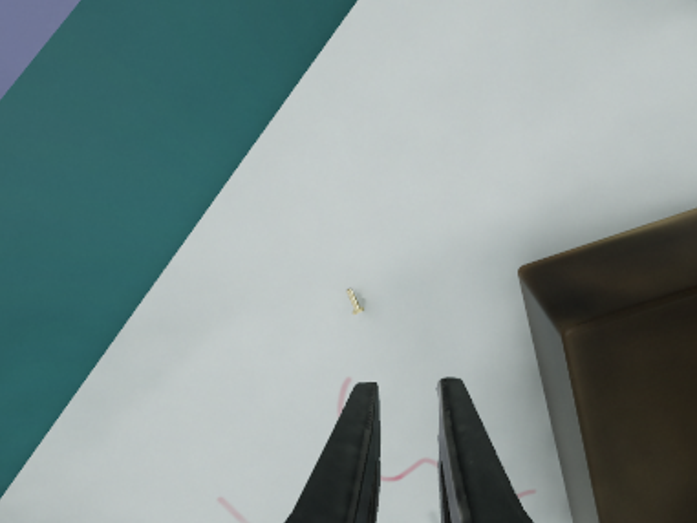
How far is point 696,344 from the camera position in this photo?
0.349 feet

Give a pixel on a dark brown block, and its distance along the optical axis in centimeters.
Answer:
(672, 357), 10.8 centimeters

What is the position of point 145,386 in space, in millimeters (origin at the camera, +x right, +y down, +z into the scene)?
(-74, 45, 183)

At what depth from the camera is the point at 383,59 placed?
0.132m

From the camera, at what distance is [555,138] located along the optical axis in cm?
13.5

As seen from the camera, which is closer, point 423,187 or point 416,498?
point 423,187

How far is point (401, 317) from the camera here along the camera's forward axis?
0.534ft

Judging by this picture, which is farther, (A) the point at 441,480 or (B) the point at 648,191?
(B) the point at 648,191

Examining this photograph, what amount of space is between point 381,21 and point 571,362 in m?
0.111

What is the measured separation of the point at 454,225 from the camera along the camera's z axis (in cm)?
14.9

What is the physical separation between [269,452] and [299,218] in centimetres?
9.7

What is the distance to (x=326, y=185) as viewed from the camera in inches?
5.84

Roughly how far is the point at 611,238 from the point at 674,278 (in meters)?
0.034

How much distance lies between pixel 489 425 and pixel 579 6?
151 mm

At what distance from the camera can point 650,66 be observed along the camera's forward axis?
0.406ft

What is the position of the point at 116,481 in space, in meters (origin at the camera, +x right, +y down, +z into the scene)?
(-0.091, 0.086, 0.201)

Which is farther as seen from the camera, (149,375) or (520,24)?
(149,375)

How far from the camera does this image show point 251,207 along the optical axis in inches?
6.05
